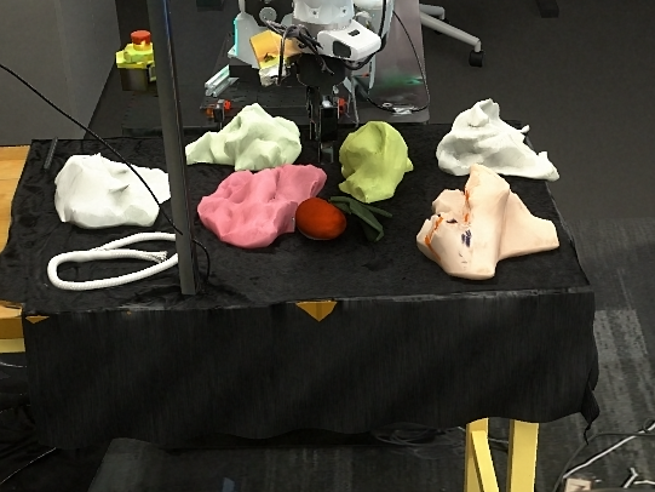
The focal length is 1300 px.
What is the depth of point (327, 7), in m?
1.854
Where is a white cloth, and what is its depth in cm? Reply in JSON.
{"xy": [457, 155], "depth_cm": 226.1}
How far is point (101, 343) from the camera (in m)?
1.923
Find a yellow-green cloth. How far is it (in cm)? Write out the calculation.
Pixel: (381, 164)
Edges: (350, 193), (395, 130)
Apparent size = sqrt((395 - 350)^2 + (193 - 130)^2) = 77 px
Real size: about 12.9 cm
Distance from the camera = focal length * real size / apparent size = 1300 * 12.9 / 77 = 217.8 cm
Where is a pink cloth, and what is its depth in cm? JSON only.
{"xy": [245, 211], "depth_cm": 205.3}
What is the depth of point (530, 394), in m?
2.010
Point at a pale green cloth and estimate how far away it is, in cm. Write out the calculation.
Pixel: (242, 138)
Edges: (197, 139), (300, 134)
Apparent size = sqrt((300 - 197)^2 + (139 - 134)^2) = 103 px
Real size: about 18.1 cm
Distance from the camera = focal length * real size / apparent size = 1300 * 18.1 / 103 = 228.4 cm
